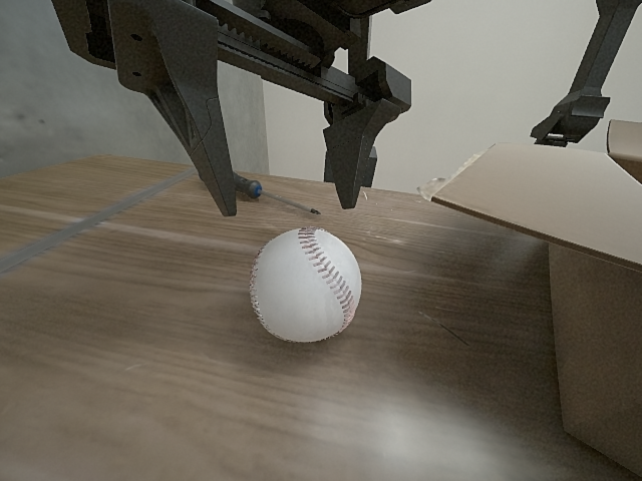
Looking through the camera, the point at (351,217) is about 0.298 meters away.
Of the screwdriver at pixel (256,189) and the white baseball at pixel (320,280), the camera is closer to the white baseball.
Between the point at (151,99) and the point at (183,238), the object deeper in the scene is the point at (183,238).
The point at (316,400) appears at a camera distance of 0.123 meters.
The camera depth at the point at (86,184) is 0.325 meters.
Of the point at (151,217) and the point at (208,472), the camera is farther from the point at (151,217).
